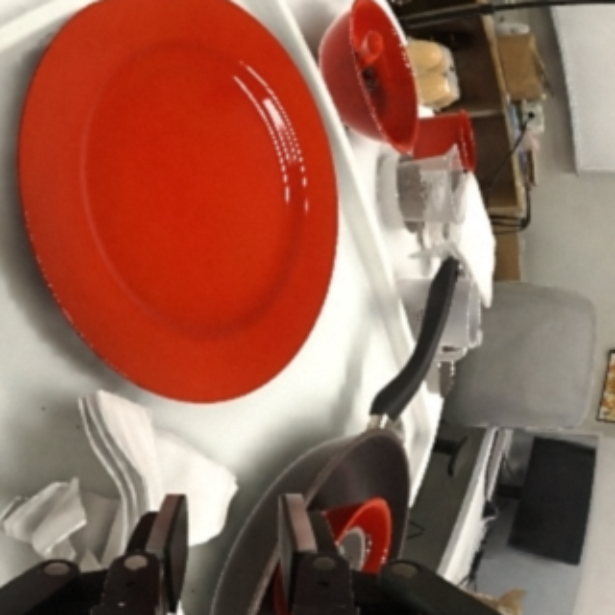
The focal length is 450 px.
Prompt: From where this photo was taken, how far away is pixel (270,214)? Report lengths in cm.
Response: That's 31.5 cm.

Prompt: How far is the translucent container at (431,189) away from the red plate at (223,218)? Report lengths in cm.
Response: roughly 27.6 cm

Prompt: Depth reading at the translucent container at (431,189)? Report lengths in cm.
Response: The depth is 46.3 cm.

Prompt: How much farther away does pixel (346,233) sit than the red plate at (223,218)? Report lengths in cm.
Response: Just about 14.8 cm.

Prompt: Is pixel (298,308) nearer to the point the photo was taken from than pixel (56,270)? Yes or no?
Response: No.

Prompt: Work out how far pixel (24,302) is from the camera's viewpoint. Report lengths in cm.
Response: That's 16.8 cm.

